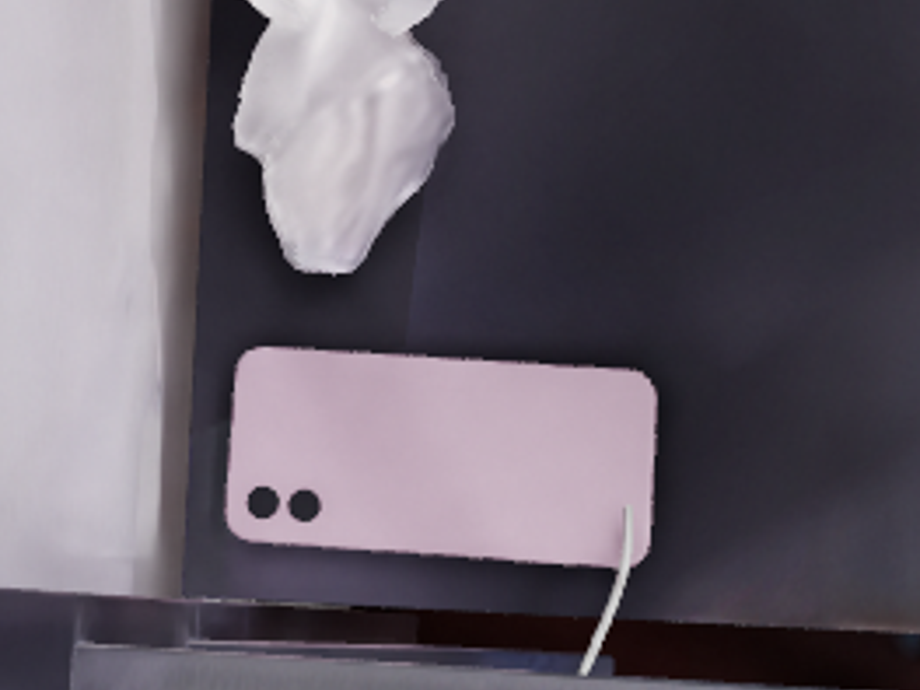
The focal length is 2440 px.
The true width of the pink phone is 6.9 cm.
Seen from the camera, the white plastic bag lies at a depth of 84.6 cm.
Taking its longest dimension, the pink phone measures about 15.1 cm.
